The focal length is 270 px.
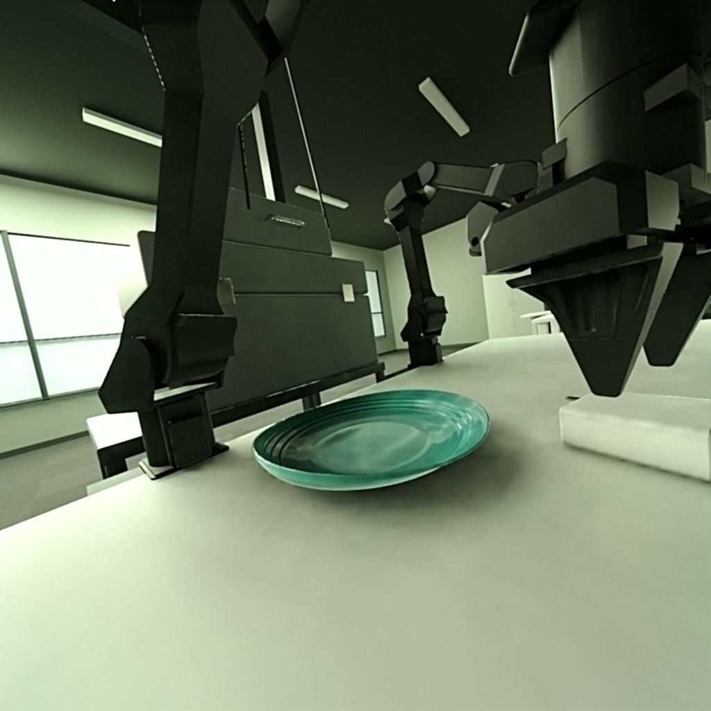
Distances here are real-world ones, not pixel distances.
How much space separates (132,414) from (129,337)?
0.593 metres

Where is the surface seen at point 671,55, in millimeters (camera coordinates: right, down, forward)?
(145, -137, 122)

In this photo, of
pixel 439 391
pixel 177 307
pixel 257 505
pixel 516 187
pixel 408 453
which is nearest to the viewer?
pixel 257 505

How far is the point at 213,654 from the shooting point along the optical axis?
87 mm

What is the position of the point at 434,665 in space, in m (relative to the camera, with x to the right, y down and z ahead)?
(0.022, 0.087, 0.075)

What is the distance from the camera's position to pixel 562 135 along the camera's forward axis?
15.6 cm

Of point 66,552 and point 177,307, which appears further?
point 177,307

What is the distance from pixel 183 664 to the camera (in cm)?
8.5

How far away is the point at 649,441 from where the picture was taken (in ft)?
0.465

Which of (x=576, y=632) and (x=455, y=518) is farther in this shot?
(x=455, y=518)

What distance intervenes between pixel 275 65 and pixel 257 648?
1.257 ft

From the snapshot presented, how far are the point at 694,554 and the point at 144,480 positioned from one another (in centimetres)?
32.8

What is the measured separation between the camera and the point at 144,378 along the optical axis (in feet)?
0.697

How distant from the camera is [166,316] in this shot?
21.2 cm

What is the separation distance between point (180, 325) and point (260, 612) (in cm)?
19.1

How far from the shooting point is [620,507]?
12.1cm

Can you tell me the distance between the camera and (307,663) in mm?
80

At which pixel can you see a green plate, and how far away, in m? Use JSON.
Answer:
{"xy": [303, 455], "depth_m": 0.215}
